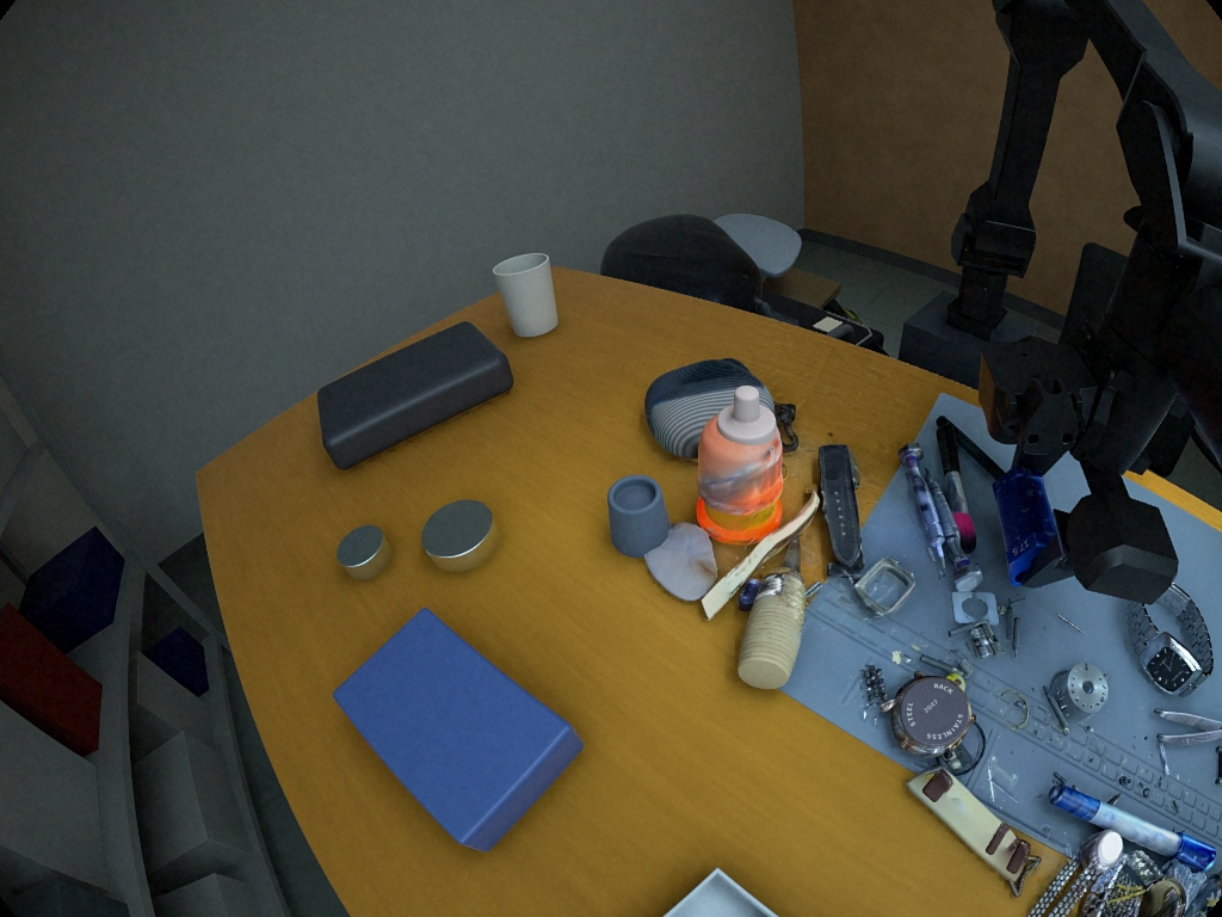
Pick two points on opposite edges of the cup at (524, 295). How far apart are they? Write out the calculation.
Physical span ≈ 6.0 cm
Edge pixels: (503, 301), (553, 289)
Span in pixels = sqrt((553 - 503)^2 + (301 - 289)^2) = 51 px
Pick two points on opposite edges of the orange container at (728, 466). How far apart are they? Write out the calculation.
Physical span ≈ 5.1 cm
Edge pixels: (698, 465), (781, 465)
Span in pixels = 781 - 698 = 83 px
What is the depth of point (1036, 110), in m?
0.258
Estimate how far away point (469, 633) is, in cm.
30.7
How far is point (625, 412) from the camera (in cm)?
45.8
